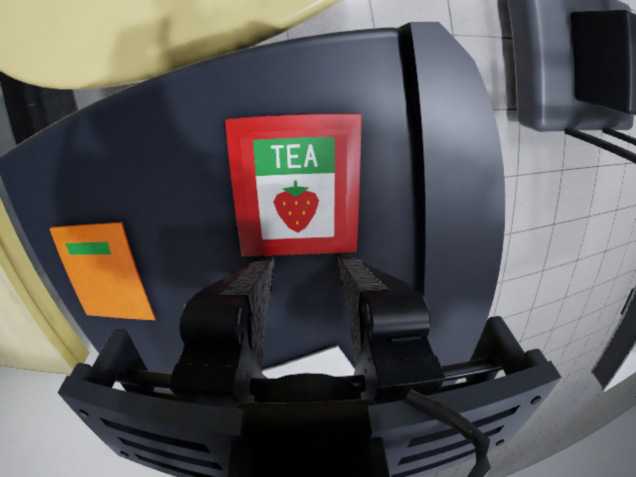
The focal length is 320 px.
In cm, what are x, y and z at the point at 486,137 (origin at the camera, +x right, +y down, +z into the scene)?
(8.5, -5.1, 13.9)

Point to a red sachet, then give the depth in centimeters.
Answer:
(317, 204), 15.7 centimeters

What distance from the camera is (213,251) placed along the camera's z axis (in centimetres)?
17.5

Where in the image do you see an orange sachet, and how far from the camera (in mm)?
(110, 268), 170 mm

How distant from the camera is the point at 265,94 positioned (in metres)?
0.135

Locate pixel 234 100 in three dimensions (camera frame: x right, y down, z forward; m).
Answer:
(-0.040, -0.065, 0.136)

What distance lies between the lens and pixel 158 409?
62mm

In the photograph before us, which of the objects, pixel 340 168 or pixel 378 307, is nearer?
pixel 378 307

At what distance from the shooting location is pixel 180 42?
0.317 metres

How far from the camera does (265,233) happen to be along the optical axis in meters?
0.164

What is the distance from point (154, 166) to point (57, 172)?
0.073 metres

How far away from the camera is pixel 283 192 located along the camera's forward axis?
0.153m

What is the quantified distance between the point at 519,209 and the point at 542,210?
159 millimetres

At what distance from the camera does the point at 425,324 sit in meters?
0.086

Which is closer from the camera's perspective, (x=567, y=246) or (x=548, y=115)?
(x=548, y=115)

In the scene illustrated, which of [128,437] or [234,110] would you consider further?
[234,110]

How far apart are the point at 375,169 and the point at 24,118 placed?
1.511m

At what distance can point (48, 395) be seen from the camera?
0.562 meters
